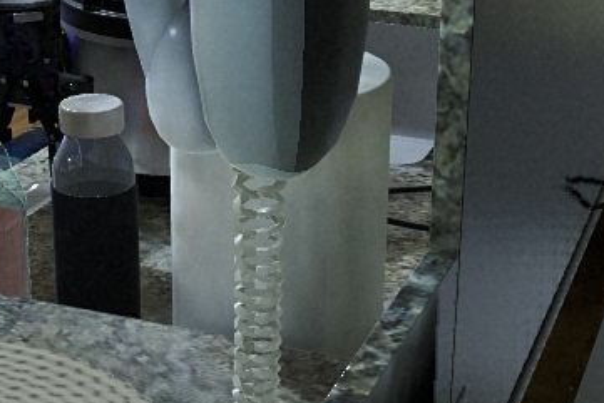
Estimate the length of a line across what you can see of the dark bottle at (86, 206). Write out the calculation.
True span ≈ 6.8 cm
Edge pixels: (52, 207), (138, 205)
Span in the image = √((138 − 52)² + (207 − 205)²) = 86 px
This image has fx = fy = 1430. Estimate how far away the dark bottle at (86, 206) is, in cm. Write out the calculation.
Depth = focal length × true span ÷ span in the image = 1430 × 6.8 ÷ 86 = 113.1 cm
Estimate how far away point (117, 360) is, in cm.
95.5
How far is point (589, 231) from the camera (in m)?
1.493
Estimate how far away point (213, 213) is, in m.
0.989
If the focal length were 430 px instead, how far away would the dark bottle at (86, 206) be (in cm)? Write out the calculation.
Depth = focal length × true span ÷ span in the image = 430 × 6.8 ÷ 86 = 34.0 cm
